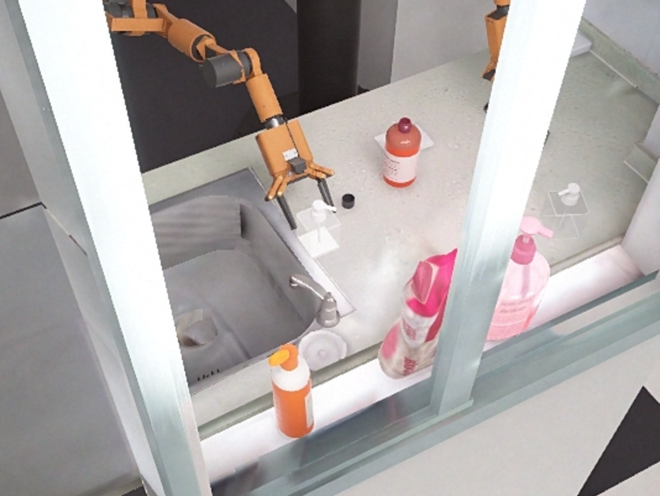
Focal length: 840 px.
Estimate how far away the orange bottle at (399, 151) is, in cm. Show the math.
Physical span ≈ 6.6 cm
Opposite edges: (384, 150), (418, 154)
Span in pixels = √((418 - 384)² + (154 - 150)²) = 34 px
Distance from the camera = focal length × physical span / span in pixels = 840 × 6.6 / 34 = 163.1 cm
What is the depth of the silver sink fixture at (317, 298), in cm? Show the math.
Physical span ≈ 11.3 cm
Opposite edges: (299, 274), (337, 325)
Span in pixels = √((337 - 299)² + (325 - 274)²) = 64 px
Distance from the camera = focal length × physical span / span in pixels = 840 × 11.3 / 64 = 148.3 cm
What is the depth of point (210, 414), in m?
1.40
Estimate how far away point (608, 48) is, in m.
1.91
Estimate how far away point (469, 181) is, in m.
1.72
